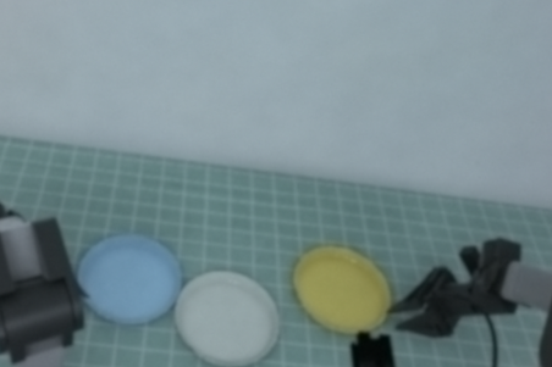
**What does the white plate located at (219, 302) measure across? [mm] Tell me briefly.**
Measured across, the white plate located at (219, 302) comes to 181 millimetres.

